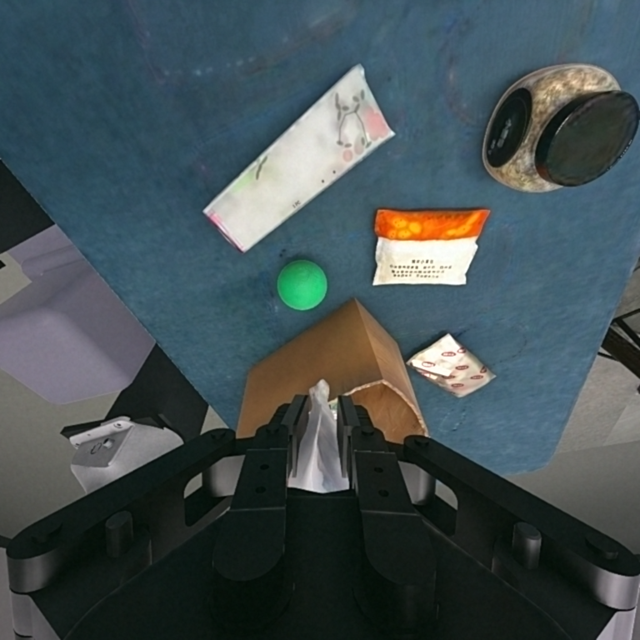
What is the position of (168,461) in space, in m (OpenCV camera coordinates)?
(-0.045, 0.042, 0.089)

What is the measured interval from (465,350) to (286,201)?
0.364 metres

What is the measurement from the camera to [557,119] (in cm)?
22.3

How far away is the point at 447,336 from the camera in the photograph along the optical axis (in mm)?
463

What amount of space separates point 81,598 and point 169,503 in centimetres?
2.5

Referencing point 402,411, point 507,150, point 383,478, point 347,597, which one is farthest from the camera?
point 402,411

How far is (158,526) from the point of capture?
7.9cm

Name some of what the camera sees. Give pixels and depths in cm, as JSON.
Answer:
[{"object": "jar", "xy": [517, 152], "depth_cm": 25.5}, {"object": "green ball", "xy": [307, 288], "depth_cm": 34.9}, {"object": "white orange packet", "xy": [430, 241], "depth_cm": 35.3}, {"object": "long white box", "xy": [277, 177], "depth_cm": 28.5}]

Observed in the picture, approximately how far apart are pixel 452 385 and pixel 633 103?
15.97 inches

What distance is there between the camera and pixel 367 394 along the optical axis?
466 millimetres

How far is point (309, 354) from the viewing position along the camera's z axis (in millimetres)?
413

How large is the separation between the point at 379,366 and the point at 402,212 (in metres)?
0.177

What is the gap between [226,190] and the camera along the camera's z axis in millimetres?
291

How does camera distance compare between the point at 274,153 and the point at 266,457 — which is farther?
the point at 274,153

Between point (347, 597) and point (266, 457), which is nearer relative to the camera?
point (347, 597)

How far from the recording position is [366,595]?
0.167 ft

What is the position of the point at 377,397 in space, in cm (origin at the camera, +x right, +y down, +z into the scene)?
(8.8, 11.8, 45.0)

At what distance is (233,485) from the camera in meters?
0.102
